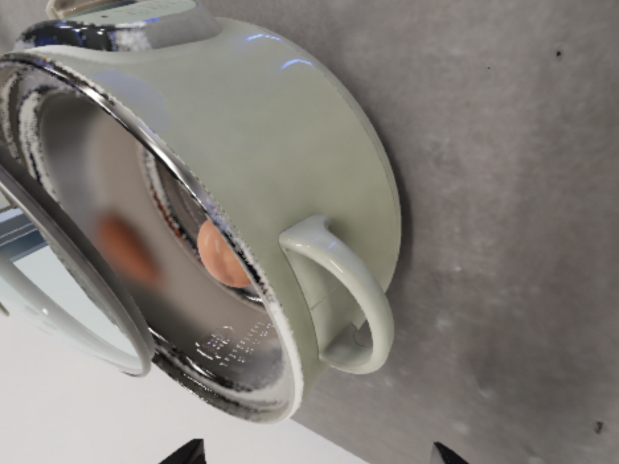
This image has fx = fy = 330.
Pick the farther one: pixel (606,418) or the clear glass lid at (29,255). Pixel (606,418).
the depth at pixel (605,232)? 6.6 inches.
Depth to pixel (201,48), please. 5.9 inches.
